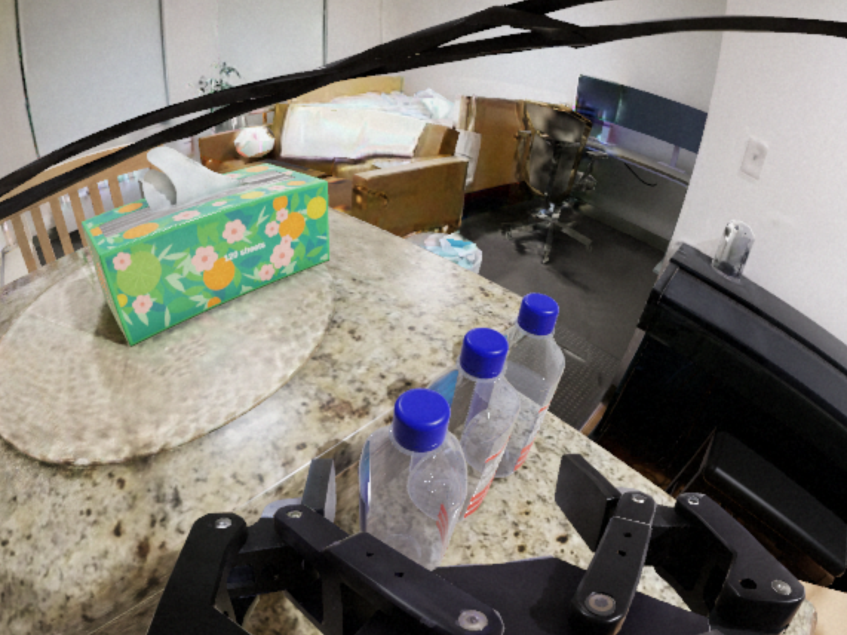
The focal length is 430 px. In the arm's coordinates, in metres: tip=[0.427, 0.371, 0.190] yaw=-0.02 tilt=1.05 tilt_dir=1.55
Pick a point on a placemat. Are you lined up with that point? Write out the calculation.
Placemat: at (177, 377)
Going straight down, the gripper lands at: (405, 609)
Offset right in the image: about -0.178 m
Offset up in the image: about 0.131 m
Image right, in the arm's axes = (cos(yaw), sin(yaw)) = (cos(-0.02), sin(-0.02)) = (1.000, -0.020)
Image up, in the arm's axes = (-sin(yaw), cos(yaw)) = (0.020, 1.000)
Move = offset right * image right + offset up * image up = -0.178 * (1.000, -0.020) + 0.131 * (0.020, 1.000) = (-0.175, 0.135) m
New position = tip + move = (0.427, 0.371) + (-0.175, 0.135) = (0.252, 0.506) m
Distance to move = sqrt((-0.175)^2 + 0.135^2) = 0.221 m
Lined up (within 0.02 m)? 0.221 >= 0.02, so no
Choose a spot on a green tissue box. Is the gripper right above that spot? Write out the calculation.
Green tissue box: at (251, 249)
Going straight down, the gripper lands at: (405, 609)
Offset right in the image: about -0.138 m
Offset up in the image: about 0.259 m
Image right, in the arm's axes = (cos(yaw), sin(yaw)) = (cos(-0.02), sin(-0.02)) = (1.000, -0.020)
Image up, in the arm's axes = (-sin(yaw), cos(yaw)) = (0.020, 1.000)
Move = offset right * image right + offset up * image up = -0.138 * (1.000, -0.020) + 0.259 * (0.020, 1.000) = (-0.133, 0.262) m
New position = tip + move = (0.427, 0.371) + (-0.133, 0.262) = (0.294, 0.633) m
Distance to move = sqrt((-0.133)^2 + 0.262^2) = 0.294 m
Lined up (within 0.02 m)? 0.294 >= 0.02, so no
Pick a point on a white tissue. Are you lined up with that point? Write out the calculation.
White tissue: at (178, 189)
Going straight down, the gripper lands at: (405, 609)
Offset right in the image: about -0.205 m
Offset up in the image: about 0.271 m
Image right, in the arm's axes = (cos(yaw), sin(yaw)) = (cos(-0.02), sin(-0.02)) = (1.000, -0.020)
Image up, in the arm's axes = (-sin(yaw), cos(yaw)) = (0.020, 1.000)
Move = offset right * image right + offset up * image up = -0.205 * (1.000, -0.020) + 0.271 * (0.020, 1.000) = (-0.200, 0.275) m
New position = tip + move = (0.427, 0.371) + (-0.200, 0.275) = (0.227, 0.646) m
Distance to move = sqrt((-0.200)^2 + 0.275^2) = 0.340 m
Lined up (within 0.02 m)? 0.340 >= 0.02, so no
